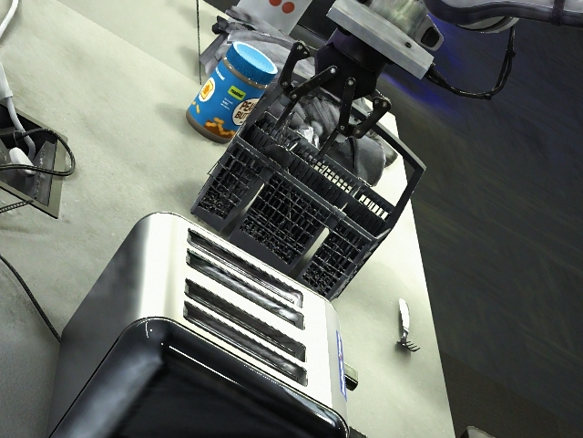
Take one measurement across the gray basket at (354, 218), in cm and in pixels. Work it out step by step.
True size: about 23.3 cm
Opposite edges: (236, 133), (385, 238)
Apparent size = sqrt((385 - 236)^2 + (238 - 133)^2) = 182 px
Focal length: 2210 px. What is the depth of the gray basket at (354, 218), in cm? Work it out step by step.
Distance = focal length * true size / apparent size = 2210 * 23.3 / 182 = 282.9 cm
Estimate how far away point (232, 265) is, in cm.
223.2
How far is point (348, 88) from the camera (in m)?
2.660
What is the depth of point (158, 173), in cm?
280.3
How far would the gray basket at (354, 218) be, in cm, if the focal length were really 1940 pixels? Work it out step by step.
Distance = focal length * true size / apparent size = 1940 * 23.3 / 182 = 248.4 cm
